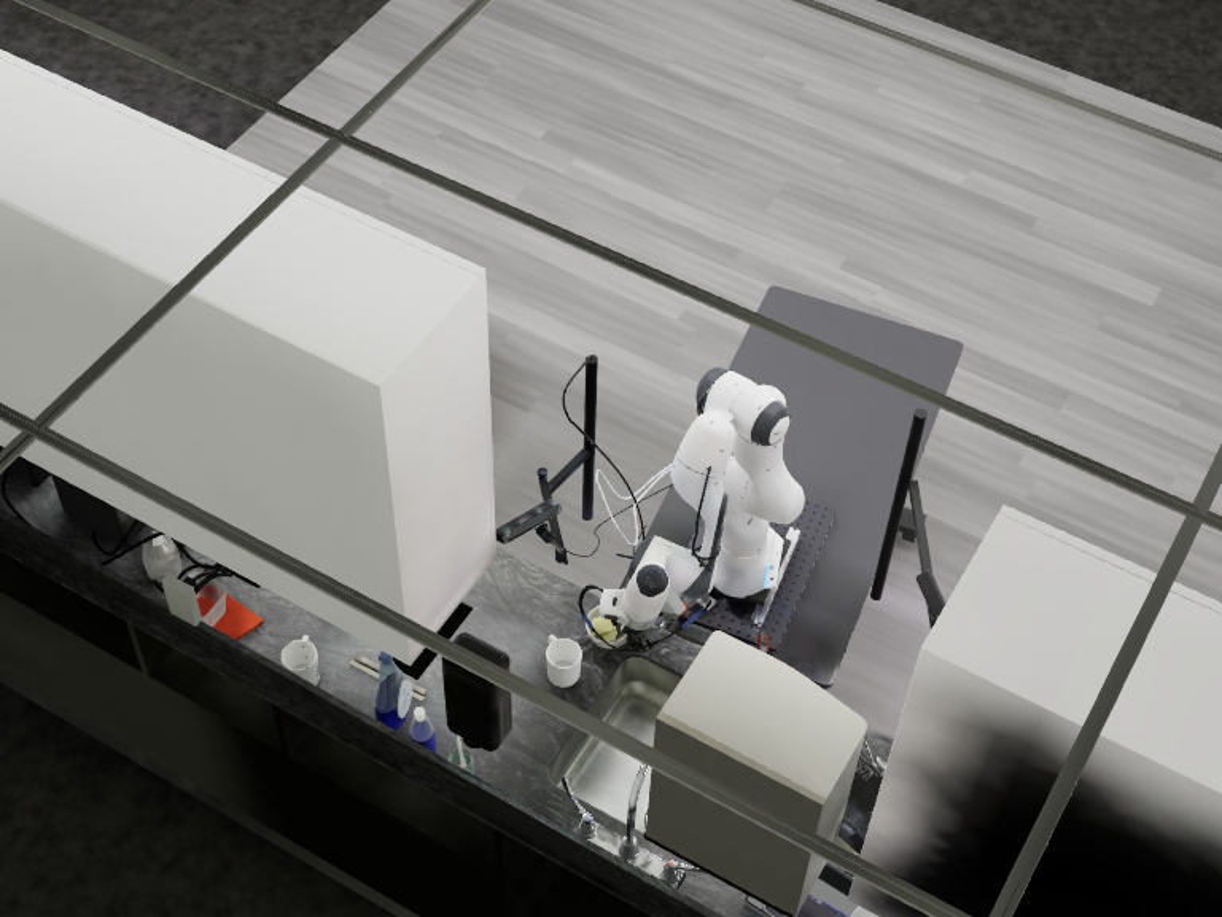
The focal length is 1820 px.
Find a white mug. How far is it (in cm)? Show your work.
Position in the image: (564, 663)
Edge pixels: (560, 687), (565, 638)
Apparent size = √((565 - 560)² + (687 - 638)²) = 49 px
Physical size ≈ 11.2 cm
Depth = focal length × physical size / apparent size = 1820 × 11.2 / 49 = 416.0 cm
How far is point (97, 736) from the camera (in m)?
4.947
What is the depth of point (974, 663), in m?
2.672
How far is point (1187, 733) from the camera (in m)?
2.607
